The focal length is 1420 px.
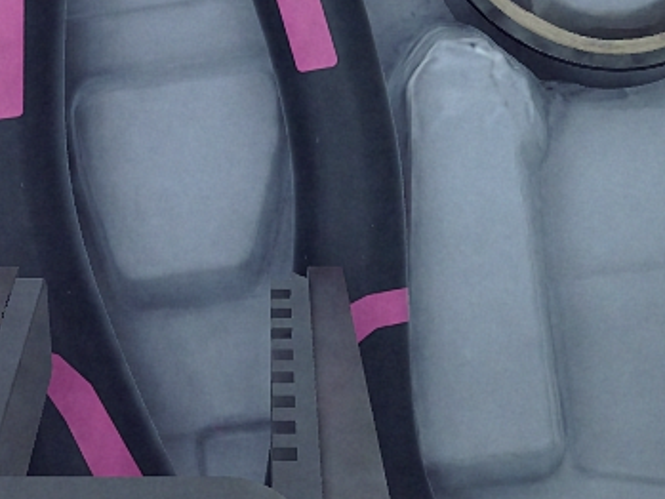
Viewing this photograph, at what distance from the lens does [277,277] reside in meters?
0.187

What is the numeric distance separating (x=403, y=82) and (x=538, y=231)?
2.5cm

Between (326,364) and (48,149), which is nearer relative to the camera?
(326,364)

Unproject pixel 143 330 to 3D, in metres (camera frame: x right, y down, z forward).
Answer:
(-0.025, 0.011, 0.187)

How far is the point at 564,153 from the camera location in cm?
18.4

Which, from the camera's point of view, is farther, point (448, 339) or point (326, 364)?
point (448, 339)

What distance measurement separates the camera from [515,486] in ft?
0.581

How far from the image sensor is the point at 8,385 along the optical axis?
12.6 centimetres

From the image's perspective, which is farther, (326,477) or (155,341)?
(155,341)

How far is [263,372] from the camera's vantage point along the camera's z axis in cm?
18.5

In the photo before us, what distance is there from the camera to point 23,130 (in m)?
0.166

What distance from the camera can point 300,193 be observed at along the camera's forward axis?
0.167 meters

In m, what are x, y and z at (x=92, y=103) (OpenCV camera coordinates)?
(-0.032, -0.019, 0.186)

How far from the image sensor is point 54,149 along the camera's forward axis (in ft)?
0.556

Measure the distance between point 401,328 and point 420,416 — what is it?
1.2cm

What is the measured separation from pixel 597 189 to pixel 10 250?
0.074 m
